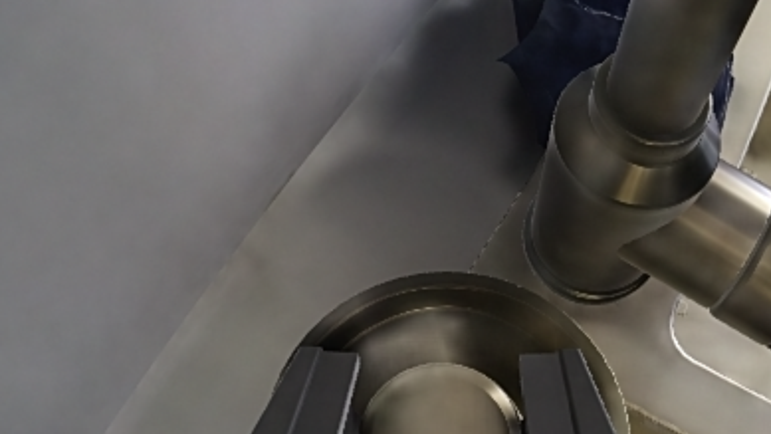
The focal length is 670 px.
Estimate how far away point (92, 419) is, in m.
0.187
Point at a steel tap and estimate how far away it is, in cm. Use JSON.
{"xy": [603, 153], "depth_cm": 15.3}
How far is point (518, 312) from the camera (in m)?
0.151
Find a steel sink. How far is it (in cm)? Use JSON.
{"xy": [668, 393], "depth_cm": 20.4}
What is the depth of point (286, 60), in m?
0.203
